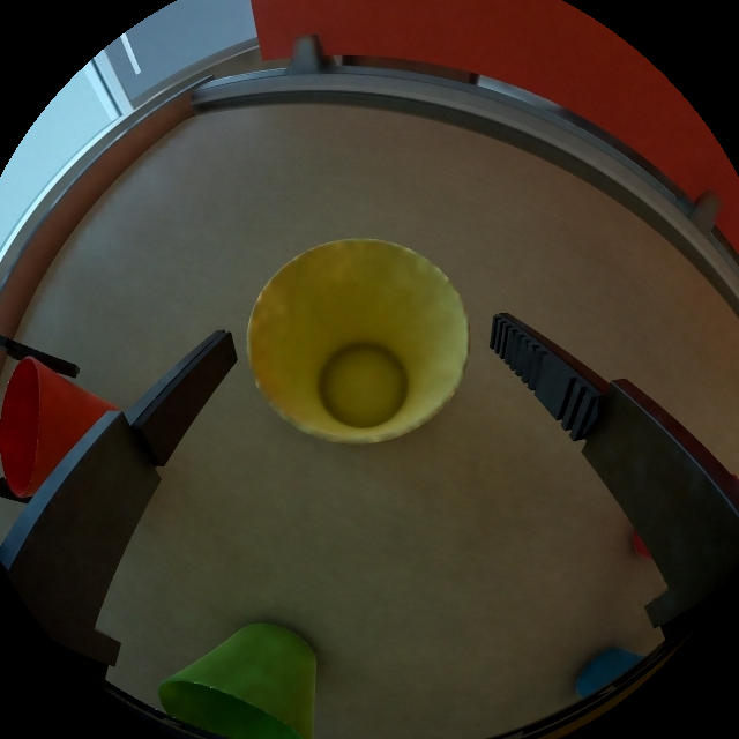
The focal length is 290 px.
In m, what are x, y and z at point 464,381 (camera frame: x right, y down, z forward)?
(0.060, 0.008, 0.173)

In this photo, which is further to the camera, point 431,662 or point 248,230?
point 248,230

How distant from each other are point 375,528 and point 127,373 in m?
0.220

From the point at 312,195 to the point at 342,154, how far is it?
0.265 feet

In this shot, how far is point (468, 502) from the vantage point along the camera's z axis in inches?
5.92

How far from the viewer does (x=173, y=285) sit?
198 mm

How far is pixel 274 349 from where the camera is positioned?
110mm

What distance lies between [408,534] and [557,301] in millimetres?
202

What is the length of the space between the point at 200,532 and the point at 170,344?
0.451ft

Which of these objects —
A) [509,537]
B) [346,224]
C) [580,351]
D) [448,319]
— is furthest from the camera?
[346,224]

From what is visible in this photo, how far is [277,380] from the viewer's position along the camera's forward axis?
105 millimetres

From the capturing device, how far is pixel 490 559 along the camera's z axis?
0.454 feet

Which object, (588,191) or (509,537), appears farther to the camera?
(588,191)

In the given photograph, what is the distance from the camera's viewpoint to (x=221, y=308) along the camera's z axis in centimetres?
19.0

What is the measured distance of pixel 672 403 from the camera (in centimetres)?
16.4

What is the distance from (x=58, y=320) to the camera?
195 millimetres

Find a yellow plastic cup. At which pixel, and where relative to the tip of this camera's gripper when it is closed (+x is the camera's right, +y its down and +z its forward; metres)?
[329,321], offset (-0.018, -0.013, 0.050)

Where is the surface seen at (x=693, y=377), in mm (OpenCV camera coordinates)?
(361, 8, 171)
